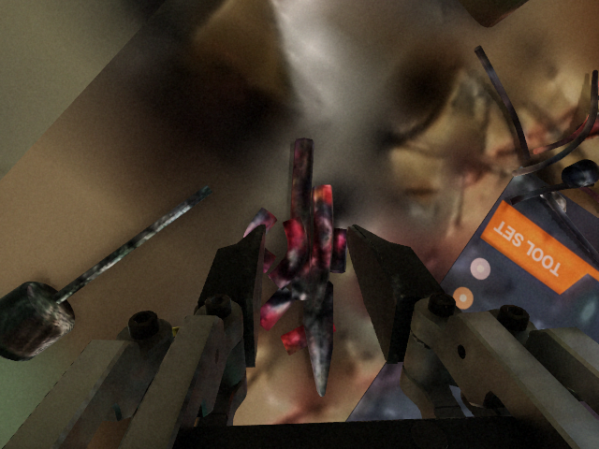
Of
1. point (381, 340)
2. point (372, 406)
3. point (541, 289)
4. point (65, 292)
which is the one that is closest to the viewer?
point (381, 340)

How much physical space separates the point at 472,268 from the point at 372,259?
0.573 feet

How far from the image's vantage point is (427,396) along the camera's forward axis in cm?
7.1

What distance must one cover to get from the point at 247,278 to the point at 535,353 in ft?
0.20

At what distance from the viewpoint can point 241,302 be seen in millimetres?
76

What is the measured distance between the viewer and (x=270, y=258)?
0.695 feet

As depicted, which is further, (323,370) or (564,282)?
(564,282)

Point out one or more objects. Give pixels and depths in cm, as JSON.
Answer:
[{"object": "rotor", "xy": [41, 311], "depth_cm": 17.8}, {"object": "pliers", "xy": [315, 314], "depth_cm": 20.6}]

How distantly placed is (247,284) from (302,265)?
0.13 m

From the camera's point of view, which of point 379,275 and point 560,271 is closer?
point 379,275

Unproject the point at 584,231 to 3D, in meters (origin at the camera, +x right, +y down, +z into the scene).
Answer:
(0.215, 0.005, 0.253)

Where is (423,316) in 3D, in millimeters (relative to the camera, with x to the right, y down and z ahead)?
(26, 19, 69)

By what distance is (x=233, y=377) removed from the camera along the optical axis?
7.0 cm

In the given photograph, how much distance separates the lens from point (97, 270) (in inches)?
7.87

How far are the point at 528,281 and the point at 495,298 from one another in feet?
0.10

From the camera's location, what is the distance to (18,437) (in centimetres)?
3.7

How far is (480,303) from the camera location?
237 mm

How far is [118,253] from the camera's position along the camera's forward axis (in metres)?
0.20
